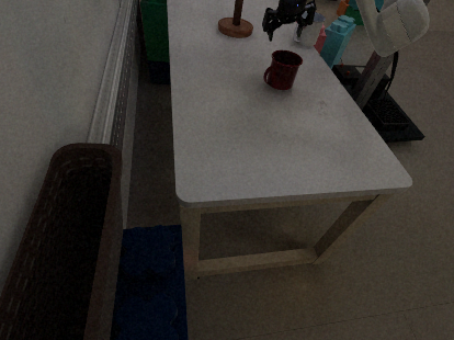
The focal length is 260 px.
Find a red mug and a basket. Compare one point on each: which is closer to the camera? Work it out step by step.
Red mug: pixel (286, 67), depth ≈ 79.8 cm
Basket: pixel (34, 309), depth ≈ 34.5 cm
Depths: 34.5 < 79.8
Closer to the camera: basket
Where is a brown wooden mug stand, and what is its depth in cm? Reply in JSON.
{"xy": [234, 25], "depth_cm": 107.8}
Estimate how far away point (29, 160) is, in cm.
40.0
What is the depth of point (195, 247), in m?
0.75
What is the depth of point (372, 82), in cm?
144.6
